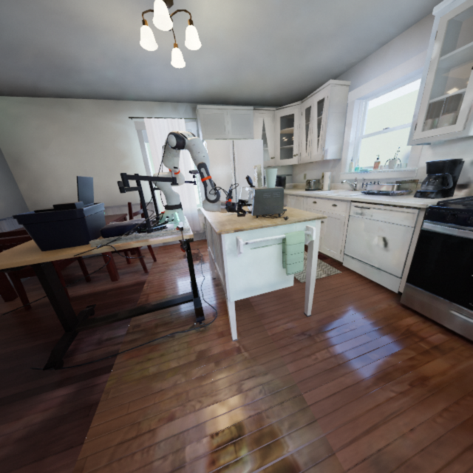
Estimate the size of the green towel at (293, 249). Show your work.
Real span ≈ 29.8 cm
Endpoints: (293, 232), (293, 274)
Span in the image = 274 − 232 = 42 px
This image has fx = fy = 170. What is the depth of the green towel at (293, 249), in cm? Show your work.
Distance from the camera = focal length × real span ÷ span in the image = 170 × 29.8 ÷ 42 = 120.6 cm
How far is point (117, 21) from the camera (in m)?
1.407
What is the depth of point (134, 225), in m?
1.237
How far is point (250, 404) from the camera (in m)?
0.942
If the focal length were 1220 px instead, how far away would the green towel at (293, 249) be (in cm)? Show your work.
Distance from the camera = focal length × real span ÷ span in the image = 1220 × 29.8 ÷ 42 = 865.6 cm
